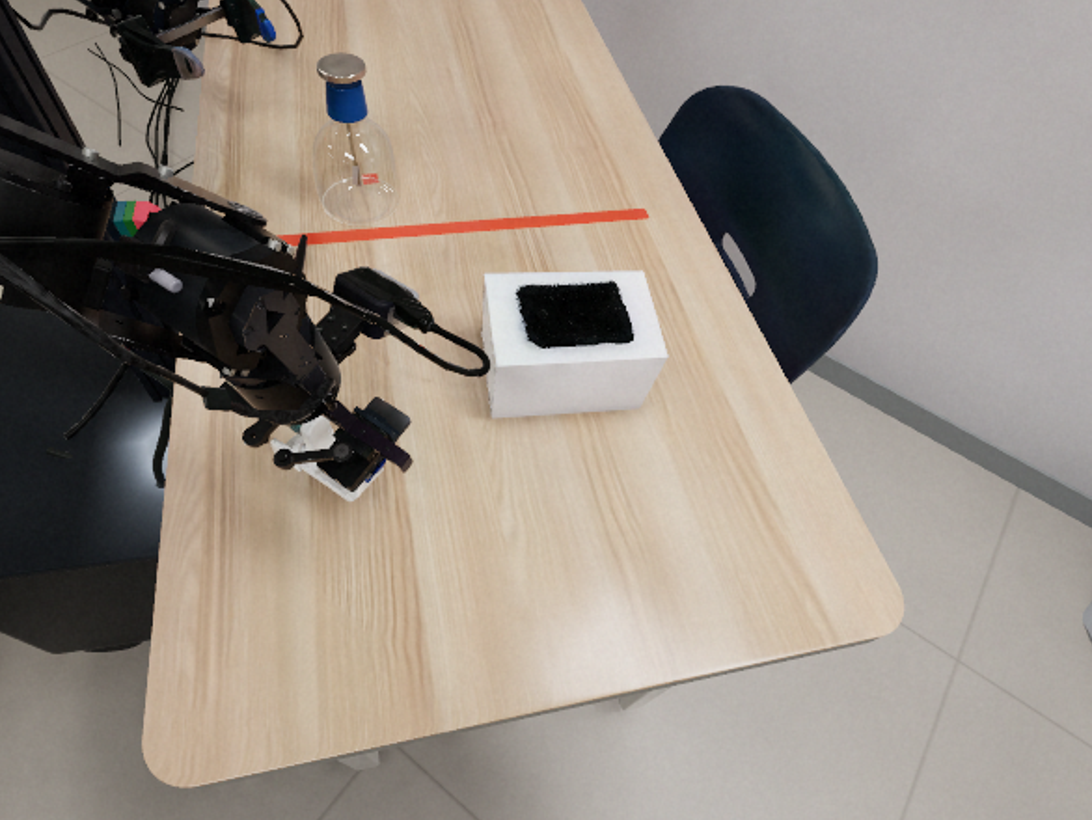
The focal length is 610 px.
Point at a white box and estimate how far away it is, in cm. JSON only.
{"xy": [574, 377], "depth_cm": 54.2}
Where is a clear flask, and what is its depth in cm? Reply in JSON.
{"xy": [364, 153], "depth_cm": 64.1}
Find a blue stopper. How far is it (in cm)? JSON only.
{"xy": [343, 88], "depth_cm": 59.9}
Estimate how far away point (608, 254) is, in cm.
71.5
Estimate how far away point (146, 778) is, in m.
1.030
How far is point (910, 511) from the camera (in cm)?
140.2
